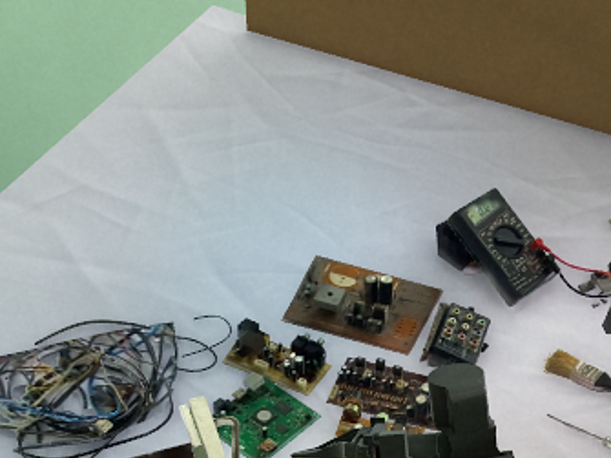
As the crow flies, the black rca jack block at 456,334 to the brown circuit board at 360,311 is 0.12 m.
From where the picture was taken, the black rca jack block at 456,334 is about 2.66 m away.
The estimated depth of the brown circuit board at 360,311 from the camera is 2.71 m.
In camera coordinates, the black multimeter at 489,219 has a depth of 2.74 m.
Out of pixel 345,17 and pixel 599,380, closest to the camera is pixel 599,380.
The depth of pixel 356,422 is 2.60 m.
